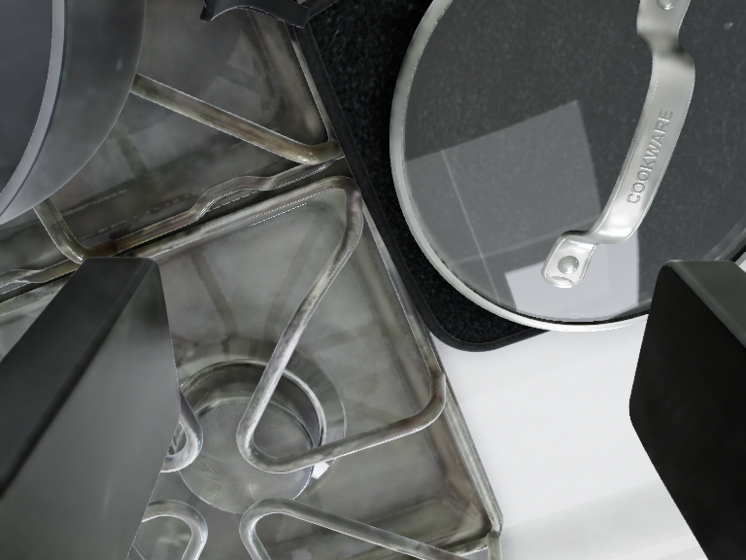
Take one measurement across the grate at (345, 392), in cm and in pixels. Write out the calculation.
Real size ≈ 9.5 cm
Opposite edges: (237, 439), (433, 354)
Apparent size = √((433 - 237)² + (439 - 354)²) = 214 px
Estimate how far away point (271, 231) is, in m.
0.31
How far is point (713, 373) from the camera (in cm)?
6.1
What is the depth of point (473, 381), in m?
0.33
